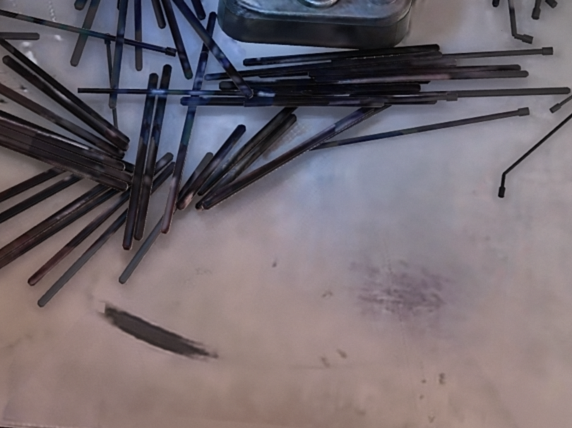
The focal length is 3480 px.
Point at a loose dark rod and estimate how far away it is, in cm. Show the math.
Location: (328, 135)
Edge pixels: (202, 207), (370, 107)
Span in the image = √((370 − 202)² + (207 − 107)²) = 196 px
Real span ≈ 9.6 cm
Distance from the camera = focal length × real span / span in the image = 3480 × 9.6 / 196 = 170.4 cm
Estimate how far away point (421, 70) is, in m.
1.637
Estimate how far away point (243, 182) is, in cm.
160.3
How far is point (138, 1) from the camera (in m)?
1.646
